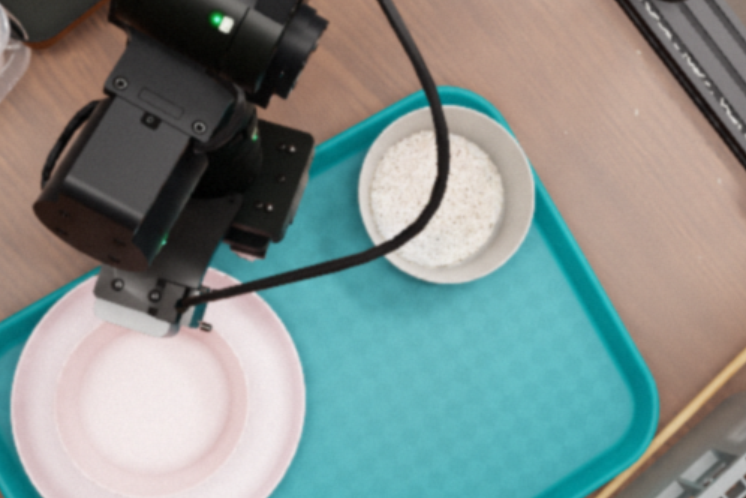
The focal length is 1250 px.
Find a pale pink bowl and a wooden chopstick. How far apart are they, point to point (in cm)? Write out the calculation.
Pale pink bowl: pixel (179, 389), depth ≈ 82.6 cm
Wooden chopstick: pixel (679, 422), depth ≈ 89.8 cm
Offset in the image plane ≈ 34.5 cm
Depth offset = 89.8 - 82.6 = 7.2 cm
Total distance = √(offset in the image plane² + depth offset²) = √(34.5² + 7.2²) = 35.2 cm
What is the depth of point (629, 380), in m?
0.89
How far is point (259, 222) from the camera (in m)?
0.66
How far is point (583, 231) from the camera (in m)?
0.90
